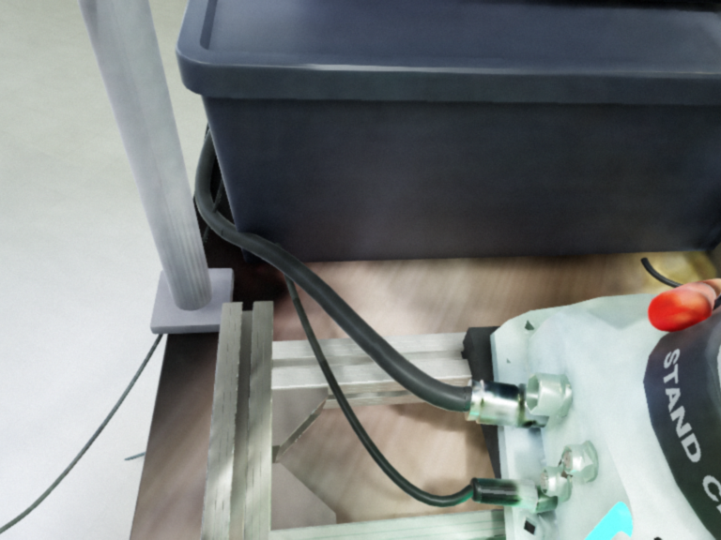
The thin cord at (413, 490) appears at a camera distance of 0.274 metres.
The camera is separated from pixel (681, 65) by 0.347 metres.
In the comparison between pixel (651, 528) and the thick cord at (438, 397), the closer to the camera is pixel (651, 528).
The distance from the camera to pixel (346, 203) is 0.417 metres.
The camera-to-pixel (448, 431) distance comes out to 0.376 metres.
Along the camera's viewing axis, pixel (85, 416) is 1.199 metres out.
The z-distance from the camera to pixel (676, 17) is 0.416 metres.
